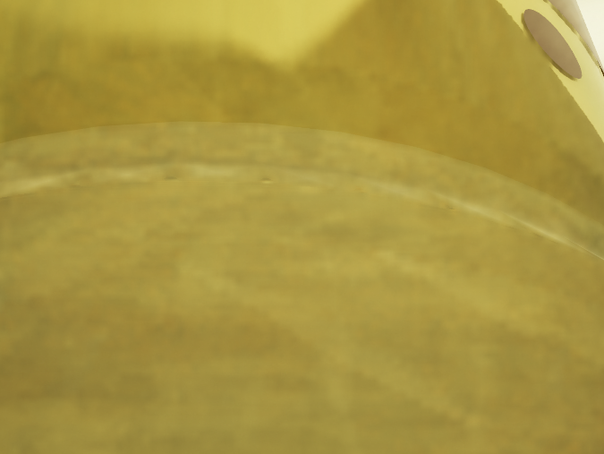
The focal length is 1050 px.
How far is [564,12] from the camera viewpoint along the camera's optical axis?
105 mm

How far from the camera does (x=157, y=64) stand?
0.074m

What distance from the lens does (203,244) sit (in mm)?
57

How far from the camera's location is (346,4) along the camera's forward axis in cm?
8.1

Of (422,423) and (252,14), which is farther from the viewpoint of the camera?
(252,14)

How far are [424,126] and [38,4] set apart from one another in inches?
1.26

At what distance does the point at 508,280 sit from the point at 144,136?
2.5 centimetres

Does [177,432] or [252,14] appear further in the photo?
[252,14]

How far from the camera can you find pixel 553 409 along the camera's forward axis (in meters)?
0.057

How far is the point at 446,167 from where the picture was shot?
7.1 centimetres

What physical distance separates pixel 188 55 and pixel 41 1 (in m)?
0.015

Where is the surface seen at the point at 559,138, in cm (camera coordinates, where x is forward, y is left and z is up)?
(8.3, -2.0, 0.7)

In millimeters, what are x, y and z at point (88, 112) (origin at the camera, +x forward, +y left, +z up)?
(70, 15, 8)

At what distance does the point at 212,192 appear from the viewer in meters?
0.060

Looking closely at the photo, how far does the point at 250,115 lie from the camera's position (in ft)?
0.230

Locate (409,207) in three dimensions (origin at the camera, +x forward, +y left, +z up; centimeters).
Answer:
(6.2, -0.6, 0.1)

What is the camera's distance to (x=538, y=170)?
0.077 metres
